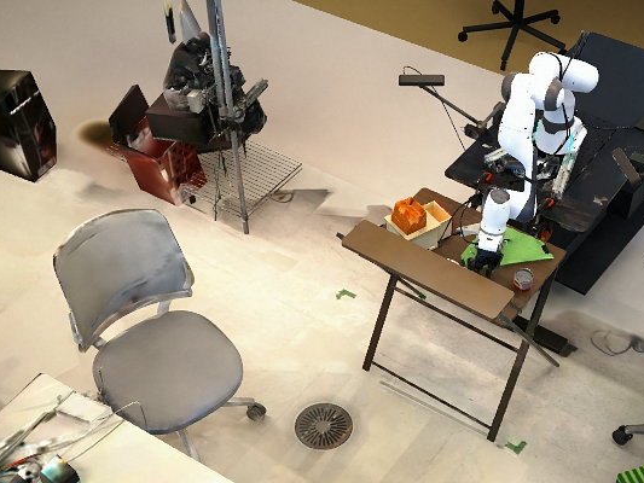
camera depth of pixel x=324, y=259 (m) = 4.77
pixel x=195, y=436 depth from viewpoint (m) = 4.07
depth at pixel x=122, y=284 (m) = 3.74
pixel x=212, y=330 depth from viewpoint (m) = 3.83
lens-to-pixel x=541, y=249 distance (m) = 3.75
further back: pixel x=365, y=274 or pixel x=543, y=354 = pixel x=365, y=274
